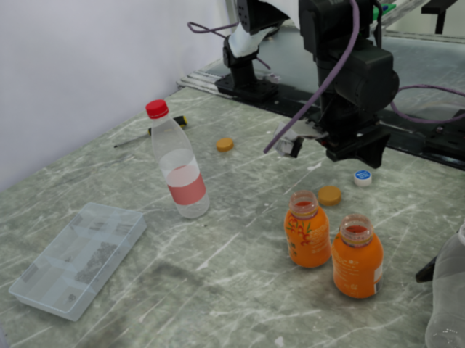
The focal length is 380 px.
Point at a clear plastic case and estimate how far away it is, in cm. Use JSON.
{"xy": [97, 254], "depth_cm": 63.9}
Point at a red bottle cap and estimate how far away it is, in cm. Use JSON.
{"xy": [155, 107], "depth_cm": 57.9}
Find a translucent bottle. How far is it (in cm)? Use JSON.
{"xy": [181, 165], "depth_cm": 62.7}
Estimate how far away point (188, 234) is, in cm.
67.5
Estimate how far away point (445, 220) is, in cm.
57.8
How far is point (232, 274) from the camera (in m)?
0.585
